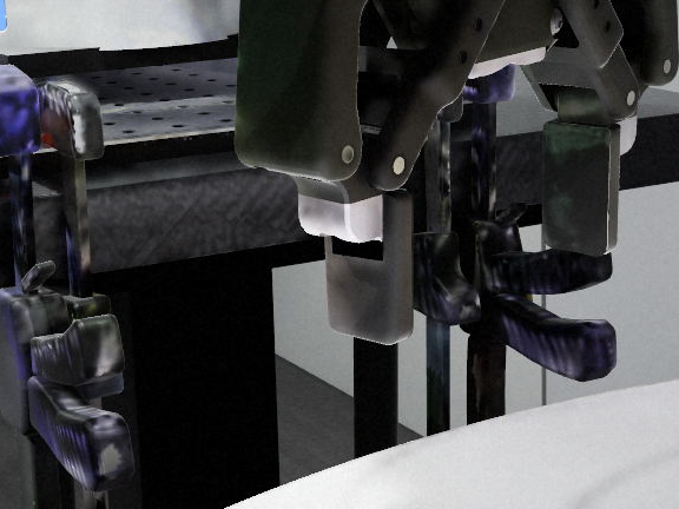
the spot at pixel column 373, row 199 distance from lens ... 35.2cm.
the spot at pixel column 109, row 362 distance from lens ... 57.8cm.
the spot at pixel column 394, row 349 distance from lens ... 81.8cm.
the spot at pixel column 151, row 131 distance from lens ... 73.3cm.
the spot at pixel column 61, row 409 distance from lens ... 61.2cm.
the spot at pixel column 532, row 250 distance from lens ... 220.1cm.
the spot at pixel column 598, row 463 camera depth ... 55.1cm.
